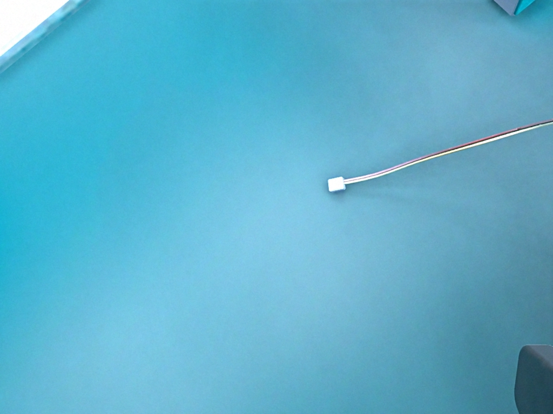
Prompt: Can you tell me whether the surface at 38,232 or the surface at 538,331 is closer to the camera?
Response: Pretty sure it's the surface at 538,331.

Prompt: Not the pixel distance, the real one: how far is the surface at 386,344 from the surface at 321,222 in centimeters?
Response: Roughly 6.0 cm in a straight line.

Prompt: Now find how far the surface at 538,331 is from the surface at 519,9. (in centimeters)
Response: Estimated: 13.8 cm.

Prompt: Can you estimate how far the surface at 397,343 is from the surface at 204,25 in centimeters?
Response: ~18.0 cm

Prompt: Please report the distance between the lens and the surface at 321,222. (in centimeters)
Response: Somewhere near 27.2 cm.

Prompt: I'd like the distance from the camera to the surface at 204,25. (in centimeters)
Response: Somewhere near 30.3 cm.

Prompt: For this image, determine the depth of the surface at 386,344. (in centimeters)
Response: I'd estimate 25.6 cm.

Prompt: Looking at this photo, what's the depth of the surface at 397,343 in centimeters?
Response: About 25.6 cm from the camera.

